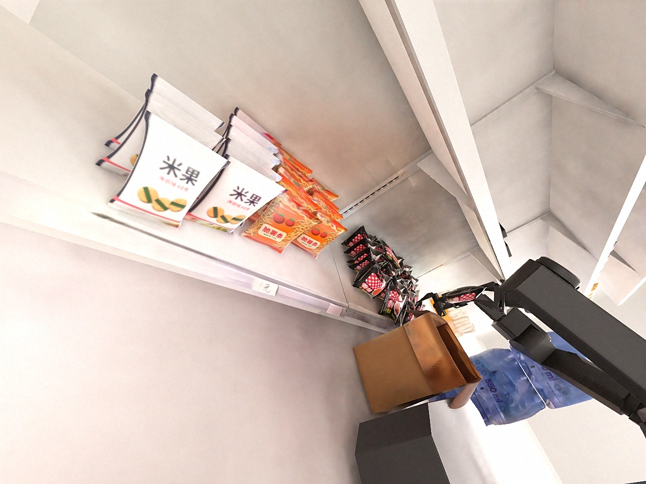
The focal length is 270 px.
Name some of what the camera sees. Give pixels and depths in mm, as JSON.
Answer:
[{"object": "black snack packet", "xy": [376, 283], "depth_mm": 1019}, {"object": "brown cardboard box", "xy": [419, 364], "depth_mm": 879}]

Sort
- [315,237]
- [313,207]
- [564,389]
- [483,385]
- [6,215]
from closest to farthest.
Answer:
[6,215] < [313,207] < [315,237] < [564,389] < [483,385]

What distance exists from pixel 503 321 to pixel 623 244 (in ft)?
4.66

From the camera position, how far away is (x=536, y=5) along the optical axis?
24.97 inches

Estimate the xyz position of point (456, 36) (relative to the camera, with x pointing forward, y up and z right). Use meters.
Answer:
(0.648, 0.488, 0.318)

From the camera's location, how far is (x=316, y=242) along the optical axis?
808 mm

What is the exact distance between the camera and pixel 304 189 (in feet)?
2.56

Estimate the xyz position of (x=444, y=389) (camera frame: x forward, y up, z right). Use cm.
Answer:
(81.3, -44.0, 36.3)

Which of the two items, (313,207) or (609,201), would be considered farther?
(609,201)

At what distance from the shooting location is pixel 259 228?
635 millimetres

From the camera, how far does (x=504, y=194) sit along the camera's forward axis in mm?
1214

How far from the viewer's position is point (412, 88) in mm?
593

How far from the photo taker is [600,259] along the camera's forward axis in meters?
1.23

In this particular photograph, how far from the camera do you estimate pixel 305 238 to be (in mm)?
785

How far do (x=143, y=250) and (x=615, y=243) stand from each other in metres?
1.90

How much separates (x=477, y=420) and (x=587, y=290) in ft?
4.33

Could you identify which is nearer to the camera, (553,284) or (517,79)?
(553,284)

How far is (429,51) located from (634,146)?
715 millimetres
